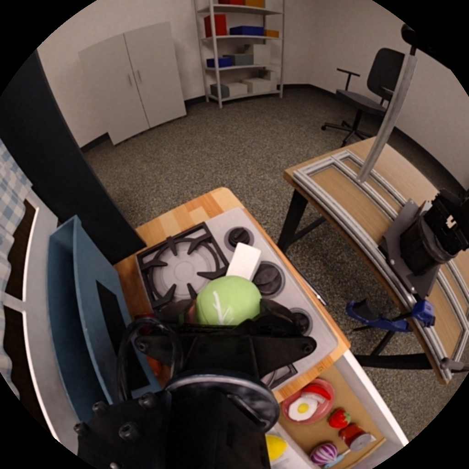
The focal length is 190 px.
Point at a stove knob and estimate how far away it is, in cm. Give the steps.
Location: (235, 236)
Edges: (228, 239), (249, 234)
Span in the image = √((249 − 228)² + (239 − 234)²) = 22 px
Real span ≈ 3.4 cm
Depth = focal length × real span / span in the image = 190 × 3.4 / 22 = 29.4 cm
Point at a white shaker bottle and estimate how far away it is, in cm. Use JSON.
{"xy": [247, 256], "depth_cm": 24.0}
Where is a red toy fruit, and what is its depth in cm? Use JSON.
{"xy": [339, 416], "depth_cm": 17.6}
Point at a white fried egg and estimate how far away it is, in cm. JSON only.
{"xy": [298, 407], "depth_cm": 21.2}
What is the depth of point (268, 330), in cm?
10.1
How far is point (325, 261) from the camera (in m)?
0.84
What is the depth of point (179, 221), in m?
0.35
